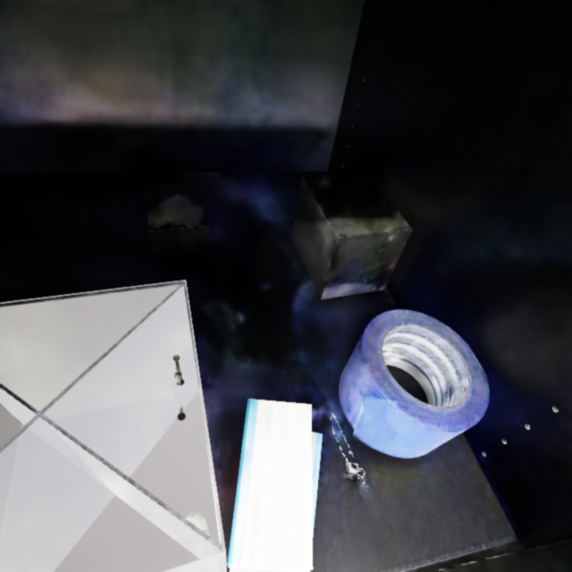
Is the blue tape roll at (394, 429) less than 100 millimetres from the camera? Write 1 for yes and 0 for no.
0

Is the spot at pixel (244, 85) set back farther from the camera than the dark box at (328, 223)? Write 1 for yes and 0 for no.
1

How far back from the lens is the spot at pixel (434, 464)?
324 millimetres

Which is nearer to us in this shot, the spot at pixel (335, 21) or the spot at pixel (335, 352)?
the spot at pixel (335, 352)

For this image, is the camera closer to the spot at pixel (567, 200) or not, when compared with the spot at pixel (538, 468)? Write 1 for yes and 0 for no.
1

From where this photo was taken, how far away is the spot at pixel (375, 219)?
398 millimetres

